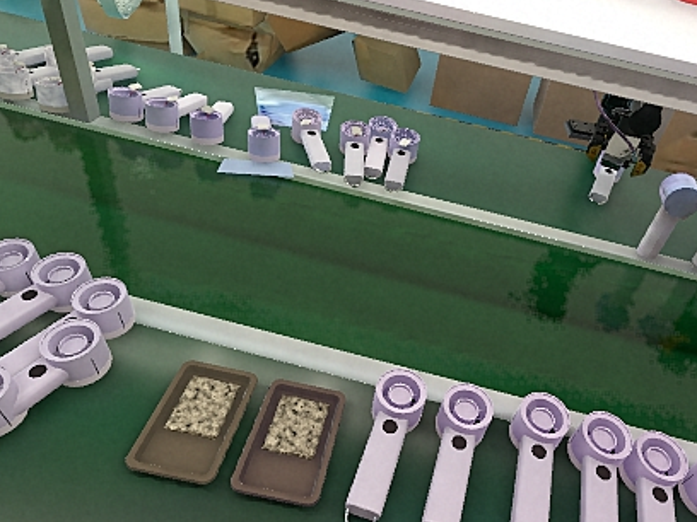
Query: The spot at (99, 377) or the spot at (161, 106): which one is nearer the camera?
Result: spot at (99, 377)
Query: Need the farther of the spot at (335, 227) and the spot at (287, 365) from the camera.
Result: spot at (335, 227)
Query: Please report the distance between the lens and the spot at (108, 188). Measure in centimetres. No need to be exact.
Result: 102
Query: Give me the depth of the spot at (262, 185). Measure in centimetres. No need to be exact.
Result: 108
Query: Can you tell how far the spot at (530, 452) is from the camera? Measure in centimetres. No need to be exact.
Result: 61
